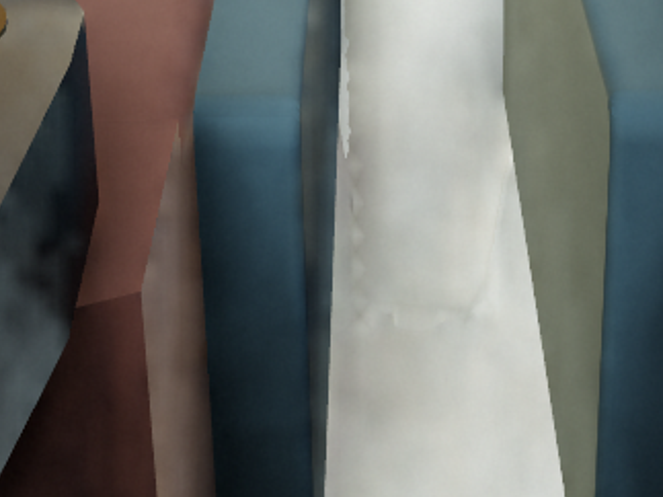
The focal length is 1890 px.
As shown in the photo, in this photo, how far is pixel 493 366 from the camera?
0.370ft

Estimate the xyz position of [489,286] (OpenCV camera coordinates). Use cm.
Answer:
(0.9, 0.2, 11.1)

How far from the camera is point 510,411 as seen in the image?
0.114 metres

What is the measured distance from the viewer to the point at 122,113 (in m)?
0.050

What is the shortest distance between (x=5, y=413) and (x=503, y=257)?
79mm

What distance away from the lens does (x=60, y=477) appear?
1.67 inches

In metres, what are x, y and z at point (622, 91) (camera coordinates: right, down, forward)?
(0.008, -0.004, 0.053)

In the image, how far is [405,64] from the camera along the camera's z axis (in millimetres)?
100

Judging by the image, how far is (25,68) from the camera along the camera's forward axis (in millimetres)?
40

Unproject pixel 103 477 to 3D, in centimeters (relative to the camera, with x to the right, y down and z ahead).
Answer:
(-0.5, 0.5, 4.3)

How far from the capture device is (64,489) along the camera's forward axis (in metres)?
0.043

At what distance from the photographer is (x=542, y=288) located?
7.6cm

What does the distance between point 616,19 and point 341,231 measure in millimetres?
53

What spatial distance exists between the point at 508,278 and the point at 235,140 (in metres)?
0.061

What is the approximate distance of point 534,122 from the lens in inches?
3.12

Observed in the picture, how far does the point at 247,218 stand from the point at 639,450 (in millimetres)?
14
